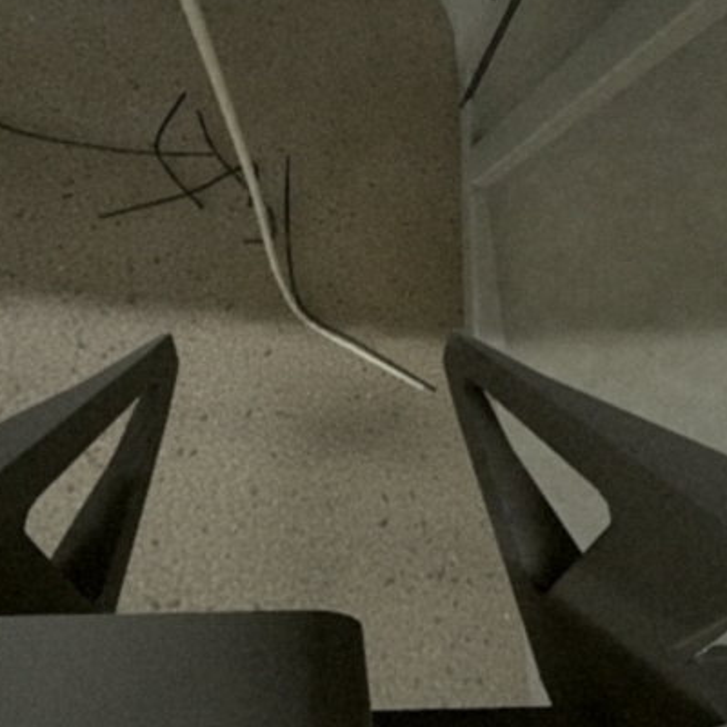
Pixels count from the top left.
Would you say the point at <475, 169> or the point at <297, 480> is farther from the camera?
(A) the point at <297, 480> (B) the point at <475, 169>
B
What's the range from the camera to the point at <126, 8>?
(A) 84.9 centimetres (B) 43.1 centimetres
B
The point at <591, 233> closer than the point at <378, 613>?
(A) Yes (B) No
A
i need the depth for the point at <51, 155>
(A) 61.1 centimetres (B) 92.8 centimetres (C) 40.2 centimetres
C
distance the point at <475, 169> and the point at <378, 613>
(A) 146.5 centimetres (B) 72.5 centimetres (C) 597.7 centimetres (D) 295.9 centimetres
B
Let me know the depth of the point at <280, 340>.
(A) 26.6 centimetres (B) 54.0 centimetres (C) 109.5 centimetres
B
Estimate the true distance between the point at <297, 480> and the point at <51, 155>.
(A) 93.8 centimetres (B) 62.2 centimetres
B
What's the length of the vector from the point at <591, 233> to the point at <126, 8>?
(A) 87.6 centimetres (B) 242.3 centimetres (C) 145.7 centimetres (D) 52.6 centimetres
A
